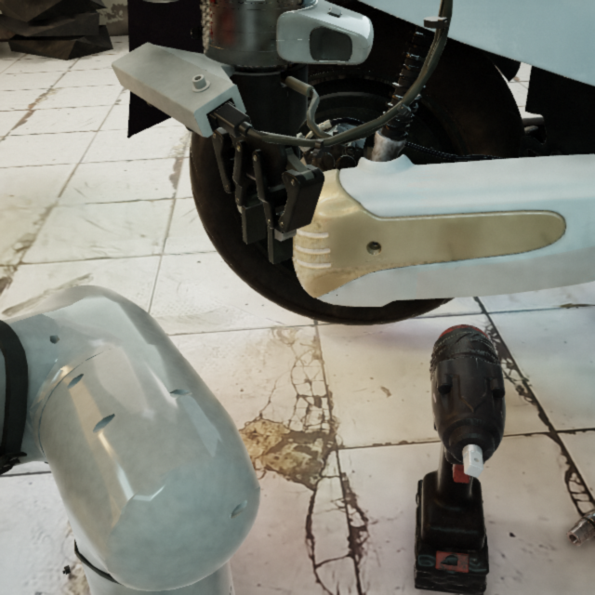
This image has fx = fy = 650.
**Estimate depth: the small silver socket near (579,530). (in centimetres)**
74.2 cm

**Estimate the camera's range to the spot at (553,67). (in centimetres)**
62.8 cm

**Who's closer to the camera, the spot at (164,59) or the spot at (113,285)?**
The spot at (164,59)

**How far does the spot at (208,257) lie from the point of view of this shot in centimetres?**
136.8 cm

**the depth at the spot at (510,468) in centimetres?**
85.1 cm

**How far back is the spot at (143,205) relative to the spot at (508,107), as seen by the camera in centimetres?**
75.7 cm

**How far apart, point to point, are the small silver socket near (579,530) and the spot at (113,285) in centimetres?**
91.7 cm

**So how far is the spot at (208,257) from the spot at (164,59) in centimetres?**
89.3 cm

